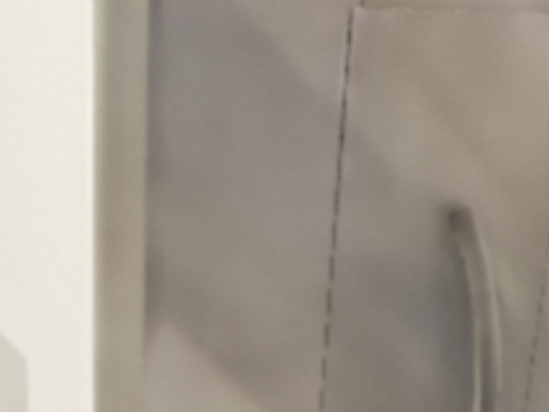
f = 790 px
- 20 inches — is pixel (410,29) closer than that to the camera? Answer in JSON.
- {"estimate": true}
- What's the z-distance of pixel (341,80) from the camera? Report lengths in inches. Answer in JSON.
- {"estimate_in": 9.6}
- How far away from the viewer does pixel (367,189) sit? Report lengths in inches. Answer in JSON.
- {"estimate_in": 10.4}
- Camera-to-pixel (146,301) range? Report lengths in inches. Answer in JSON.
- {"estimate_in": 8.6}
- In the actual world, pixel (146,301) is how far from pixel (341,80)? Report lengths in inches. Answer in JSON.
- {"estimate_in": 3.5}
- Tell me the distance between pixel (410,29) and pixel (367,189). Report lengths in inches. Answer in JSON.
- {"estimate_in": 2.2}
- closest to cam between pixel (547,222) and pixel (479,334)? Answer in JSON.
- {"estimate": "pixel (479,334)"}
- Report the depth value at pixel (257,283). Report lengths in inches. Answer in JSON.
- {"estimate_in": 9.6}
